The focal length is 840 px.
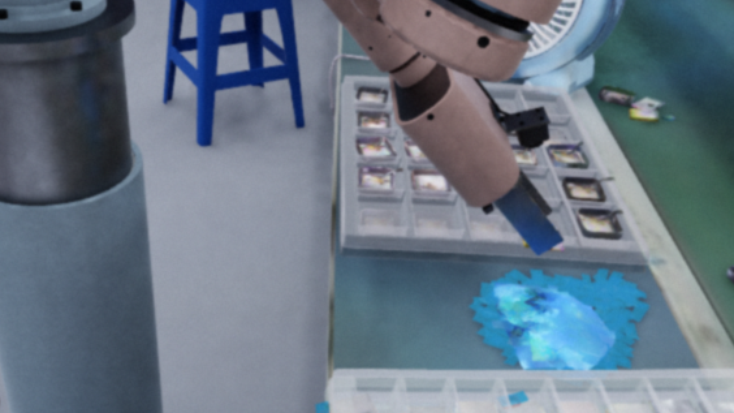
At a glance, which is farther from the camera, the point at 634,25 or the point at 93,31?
the point at 634,25

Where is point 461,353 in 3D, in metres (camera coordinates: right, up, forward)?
(0.079, -0.124, 0.709)

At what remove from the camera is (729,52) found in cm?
137.6

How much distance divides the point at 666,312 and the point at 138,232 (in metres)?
0.51

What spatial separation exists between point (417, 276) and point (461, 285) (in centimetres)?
4.2

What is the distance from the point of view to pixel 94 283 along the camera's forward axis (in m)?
0.81

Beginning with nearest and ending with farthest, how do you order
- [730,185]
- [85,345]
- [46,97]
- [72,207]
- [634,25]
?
[46,97]
[72,207]
[85,345]
[730,185]
[634,25]

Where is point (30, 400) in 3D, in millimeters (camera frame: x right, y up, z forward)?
(-363, -209, 881)

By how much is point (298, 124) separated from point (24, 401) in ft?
6.15

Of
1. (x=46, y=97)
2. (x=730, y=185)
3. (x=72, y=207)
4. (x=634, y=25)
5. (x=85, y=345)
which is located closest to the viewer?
(x=46, y=97)

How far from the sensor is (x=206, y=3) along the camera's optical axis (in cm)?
238.0

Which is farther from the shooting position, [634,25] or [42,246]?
[634,25]

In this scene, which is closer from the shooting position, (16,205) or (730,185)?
(16,205)

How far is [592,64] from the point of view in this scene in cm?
120.8

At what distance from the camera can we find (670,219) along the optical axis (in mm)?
926

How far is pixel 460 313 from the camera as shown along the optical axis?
75.5 centimetres

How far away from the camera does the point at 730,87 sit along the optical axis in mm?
1253

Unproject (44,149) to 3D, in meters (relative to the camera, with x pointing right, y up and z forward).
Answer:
(-0.284, 0.050, 0.732)

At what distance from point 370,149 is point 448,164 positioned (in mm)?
345

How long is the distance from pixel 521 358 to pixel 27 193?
0.46m

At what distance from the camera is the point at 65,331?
82.6cm

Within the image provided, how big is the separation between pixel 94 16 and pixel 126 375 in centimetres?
39.0

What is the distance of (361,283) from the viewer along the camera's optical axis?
78.1 centimetres
